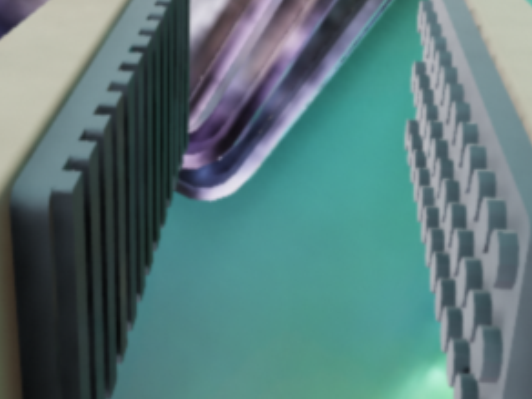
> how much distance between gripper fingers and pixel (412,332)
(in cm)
8
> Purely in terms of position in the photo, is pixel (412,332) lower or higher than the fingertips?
lower
